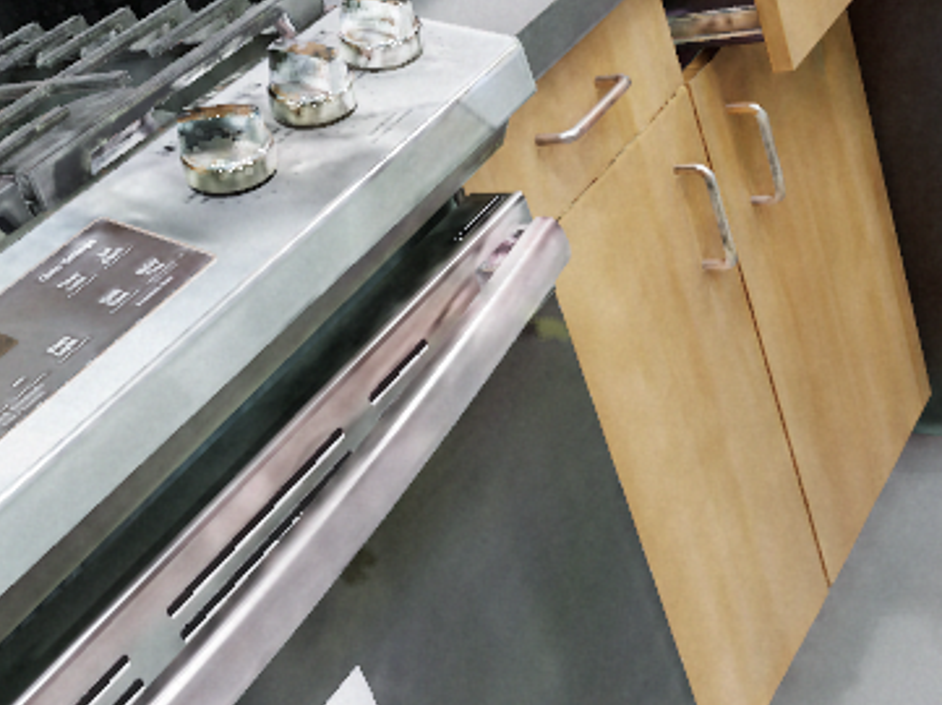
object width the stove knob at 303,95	1.9 inches
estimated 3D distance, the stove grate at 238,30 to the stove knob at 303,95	4.1 inches
